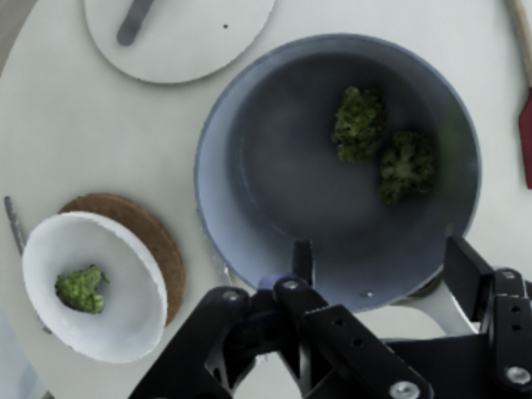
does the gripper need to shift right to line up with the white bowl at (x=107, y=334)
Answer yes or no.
no
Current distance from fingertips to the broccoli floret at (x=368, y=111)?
about 16.2 centimeters
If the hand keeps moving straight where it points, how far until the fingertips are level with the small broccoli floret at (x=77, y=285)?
about 14.8 centimeters
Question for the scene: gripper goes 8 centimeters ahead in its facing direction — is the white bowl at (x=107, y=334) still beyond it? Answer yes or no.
yes
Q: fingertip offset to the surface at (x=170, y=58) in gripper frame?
16.1 centimeters left / 10.3 centimeters up / 20.3 centimeters forward
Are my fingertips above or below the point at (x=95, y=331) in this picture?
above
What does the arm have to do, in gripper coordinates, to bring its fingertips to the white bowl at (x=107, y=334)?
26.9 centimeters left / 19.6 centimeters down / 17.6 centimeters forward
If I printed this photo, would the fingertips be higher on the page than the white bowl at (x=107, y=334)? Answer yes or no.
yes
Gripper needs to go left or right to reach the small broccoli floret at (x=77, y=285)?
left
